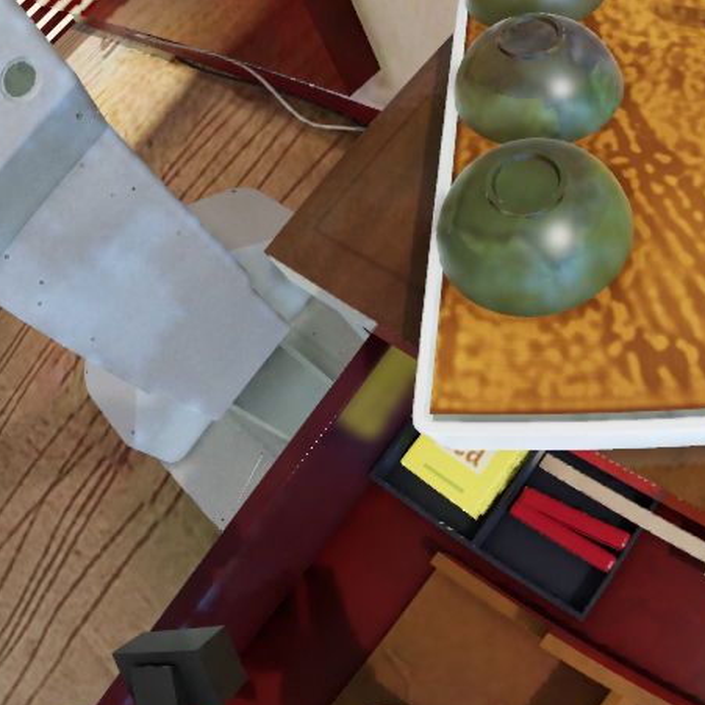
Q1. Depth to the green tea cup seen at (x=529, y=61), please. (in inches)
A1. 8.9 inches.

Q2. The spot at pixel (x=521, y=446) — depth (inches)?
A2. 8.6 inches.

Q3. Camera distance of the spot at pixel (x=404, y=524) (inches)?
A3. 16.3 inches.

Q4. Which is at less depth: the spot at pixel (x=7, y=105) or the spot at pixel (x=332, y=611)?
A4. The spot at pixel (x=7, y=105).

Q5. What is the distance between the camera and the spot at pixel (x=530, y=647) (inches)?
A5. 13.6 inches.

